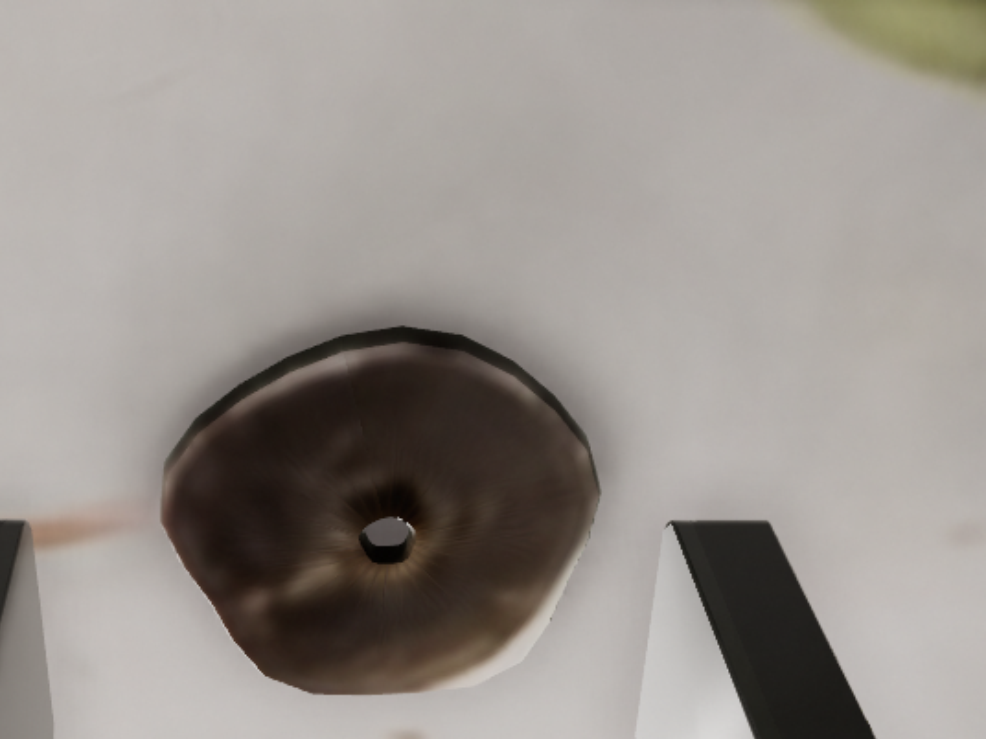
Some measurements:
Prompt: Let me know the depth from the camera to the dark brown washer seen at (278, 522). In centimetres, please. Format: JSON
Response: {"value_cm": 11.7}

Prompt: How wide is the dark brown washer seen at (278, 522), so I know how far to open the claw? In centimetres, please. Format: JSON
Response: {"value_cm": 3.2}

